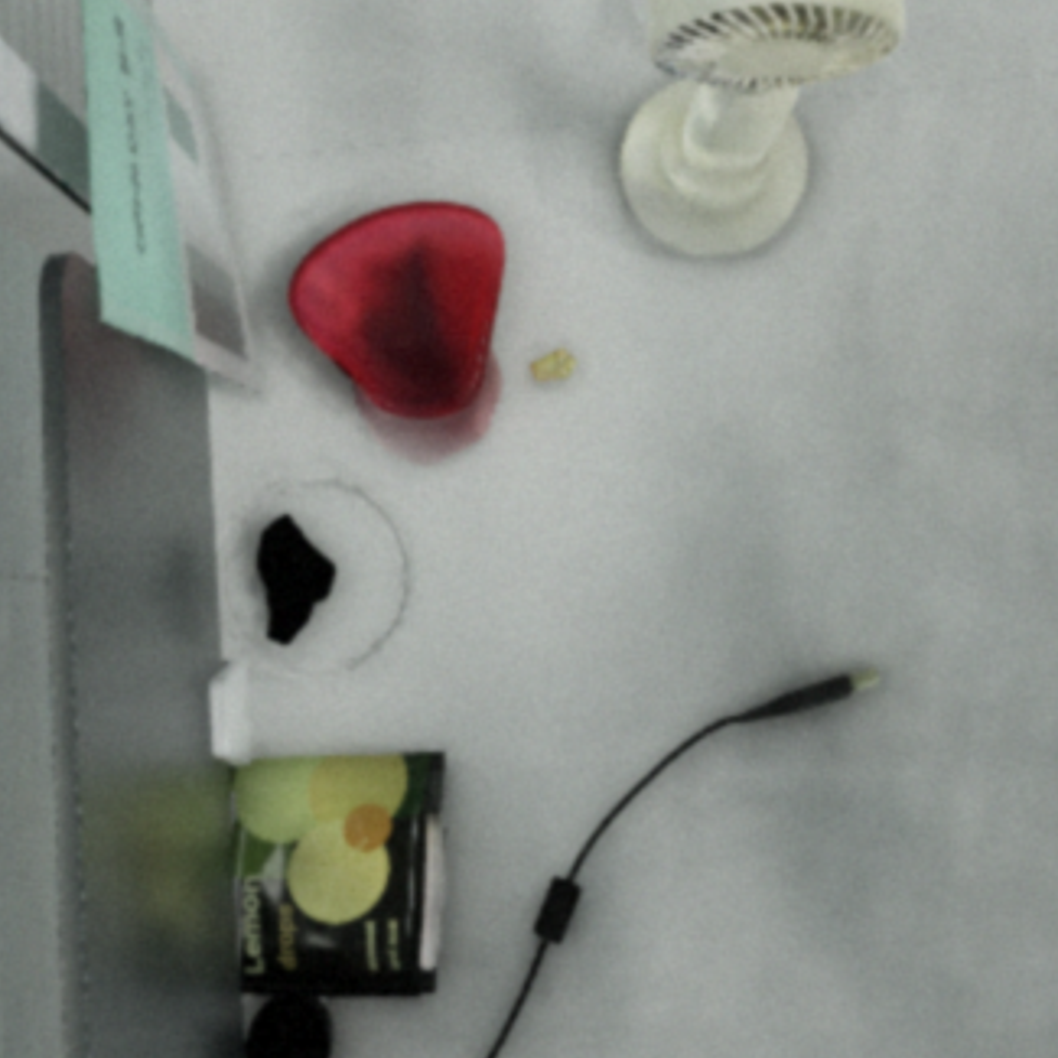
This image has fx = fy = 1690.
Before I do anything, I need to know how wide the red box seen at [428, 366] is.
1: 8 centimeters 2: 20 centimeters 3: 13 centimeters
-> 1
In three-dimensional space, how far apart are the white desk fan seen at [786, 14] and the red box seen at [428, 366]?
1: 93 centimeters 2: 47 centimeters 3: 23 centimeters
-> 3
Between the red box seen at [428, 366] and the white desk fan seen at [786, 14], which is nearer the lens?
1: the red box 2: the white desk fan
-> 2
